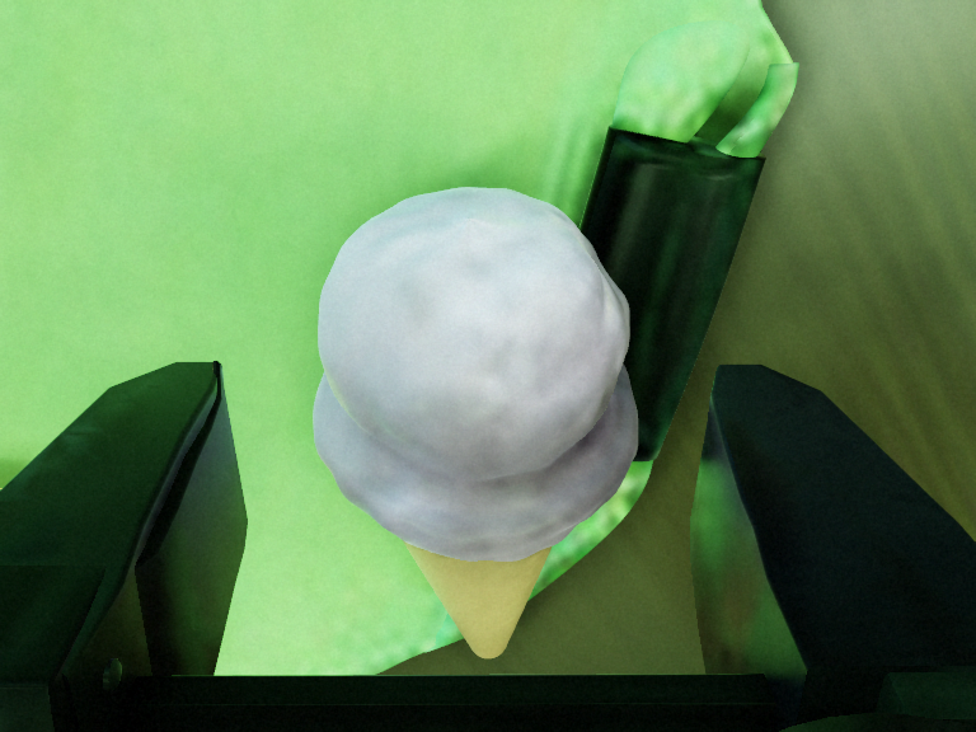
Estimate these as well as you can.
* **width of the ice cream cone in scene:** 3.9 cm
* **depth to the ice cream cone:** 10.1 cm
